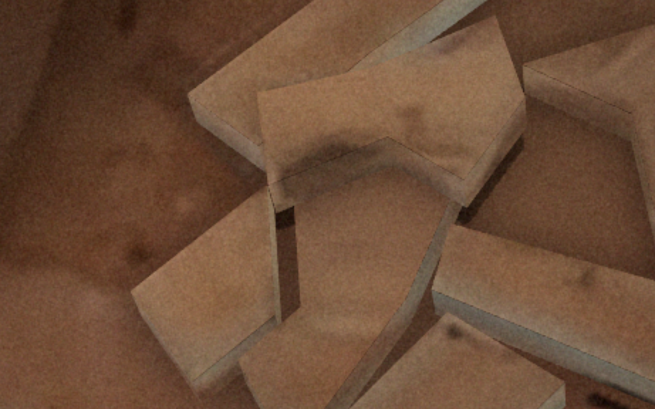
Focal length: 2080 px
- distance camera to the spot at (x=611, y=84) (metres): 0.49
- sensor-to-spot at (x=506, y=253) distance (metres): 0.47
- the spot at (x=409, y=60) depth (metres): 0.48
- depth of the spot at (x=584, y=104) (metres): 0.49
